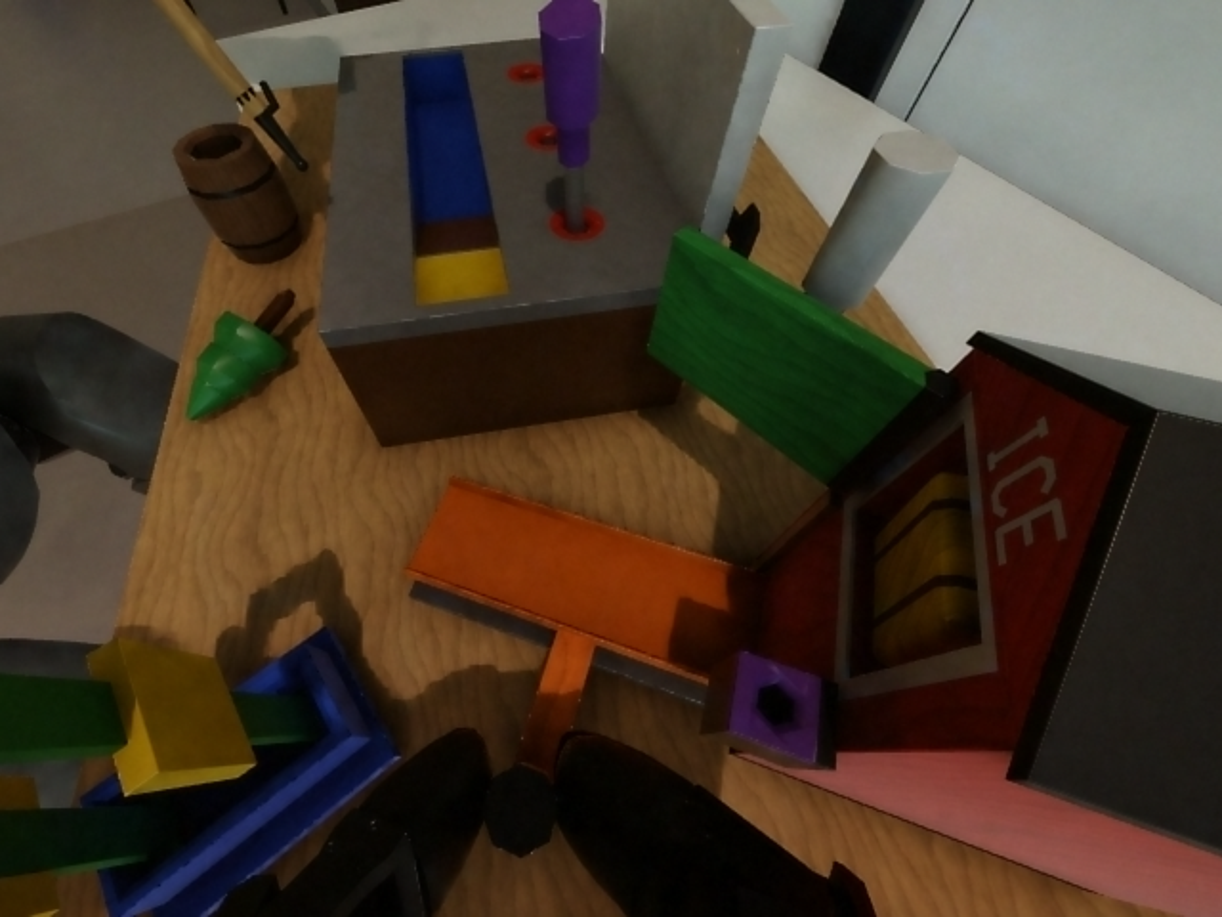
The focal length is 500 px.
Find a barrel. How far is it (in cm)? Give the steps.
Position in the image: (210, 170)
Edge pixels: (204, 217), (278, 169)
Size in the image = sqrt((278 - 204)**2 + (217 - 169)**2) = 88 px
Physical size ~ 4.2 cm
Distance = focal length * physical size / size in the image = 500 * 4.2 / 88 = 23.9 cm
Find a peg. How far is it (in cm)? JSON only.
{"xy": [581, 63], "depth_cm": 11.6}
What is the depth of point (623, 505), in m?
0.19
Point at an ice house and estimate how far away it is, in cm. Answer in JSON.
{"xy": [1173, 530], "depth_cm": 5.2}
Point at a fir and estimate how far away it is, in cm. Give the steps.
Position in the image: (224, 369)
Edge pixels: (191, 390), (293, 302)
Size in the image = sqrt((293 - 191)**2 + (390 - 302)**2) = 135 px
Physical size ~ 5.6 cm
Distance = focal length * physical size / size in the image = 500 * 5.6 / 135 = 20.7 cm
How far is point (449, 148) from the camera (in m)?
0.24
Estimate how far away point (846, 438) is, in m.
0.10
